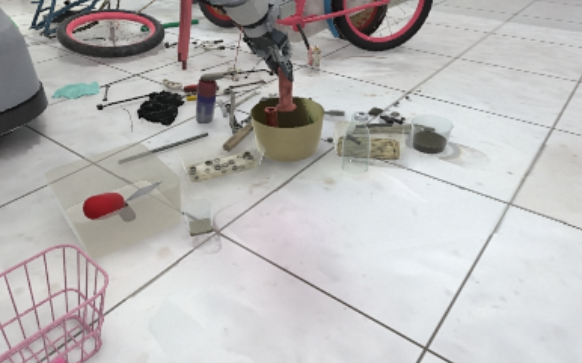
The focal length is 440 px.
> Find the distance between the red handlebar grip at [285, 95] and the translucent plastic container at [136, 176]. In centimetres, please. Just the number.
34.7
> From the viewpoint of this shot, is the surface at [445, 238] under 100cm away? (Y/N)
Y
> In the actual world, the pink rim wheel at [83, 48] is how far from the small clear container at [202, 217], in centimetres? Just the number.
106.2
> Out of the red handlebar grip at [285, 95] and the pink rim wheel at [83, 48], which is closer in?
red handlebar grip
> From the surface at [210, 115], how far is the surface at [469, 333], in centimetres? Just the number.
77.7
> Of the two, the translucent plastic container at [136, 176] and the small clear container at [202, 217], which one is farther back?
translucent plastic container
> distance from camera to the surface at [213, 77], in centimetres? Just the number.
103.4
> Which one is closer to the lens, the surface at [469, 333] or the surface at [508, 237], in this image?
surface at [469, 333]
